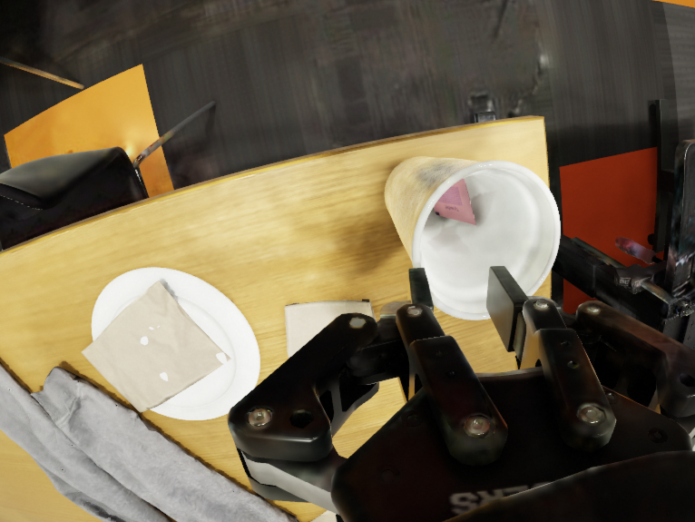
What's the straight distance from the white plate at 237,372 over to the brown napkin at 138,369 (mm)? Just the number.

109

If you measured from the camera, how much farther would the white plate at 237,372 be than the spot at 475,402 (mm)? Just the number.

300

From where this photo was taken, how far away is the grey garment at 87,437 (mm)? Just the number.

389

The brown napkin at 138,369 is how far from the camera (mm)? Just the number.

355

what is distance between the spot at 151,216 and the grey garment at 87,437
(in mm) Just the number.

325

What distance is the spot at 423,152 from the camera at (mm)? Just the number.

317

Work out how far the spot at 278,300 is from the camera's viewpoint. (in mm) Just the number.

354

